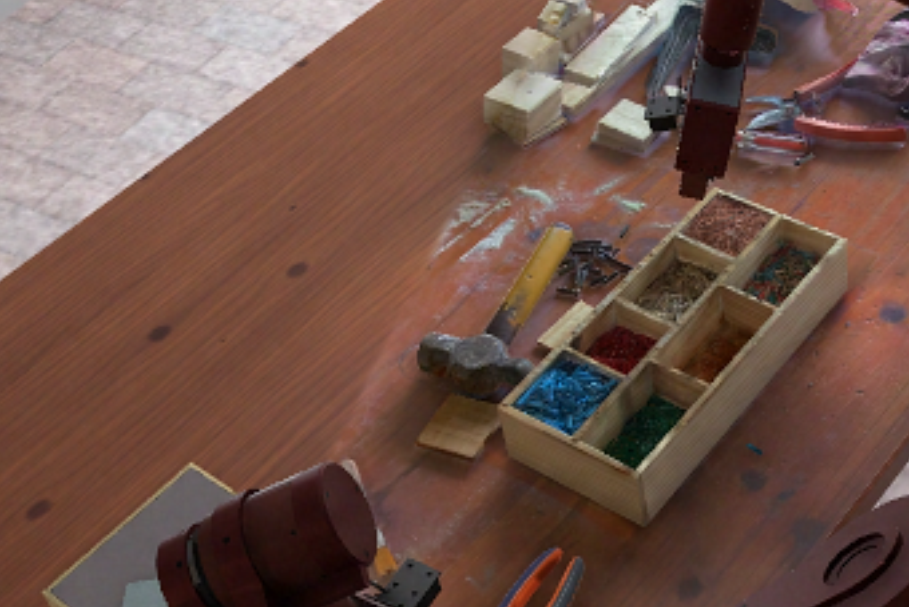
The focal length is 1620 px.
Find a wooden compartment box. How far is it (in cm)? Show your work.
Pixel: (723, 405)
Opposite edges: (612, 291), (745, 406)
Span in the image = √((745 - 612)² + (406 - 291)²) = 176 px
Real span ≈ 15.3 cm
Depth = focal length · real span / span in the image = 1620 · 15.3 / 176 = 140.8 cm
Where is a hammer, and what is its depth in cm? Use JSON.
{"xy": [469, 354], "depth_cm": 140.1}
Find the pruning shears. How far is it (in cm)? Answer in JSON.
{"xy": [811, 92], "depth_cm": 166.9}
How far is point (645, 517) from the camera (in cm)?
128.2
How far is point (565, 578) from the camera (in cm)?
122.3
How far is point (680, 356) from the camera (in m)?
1.38
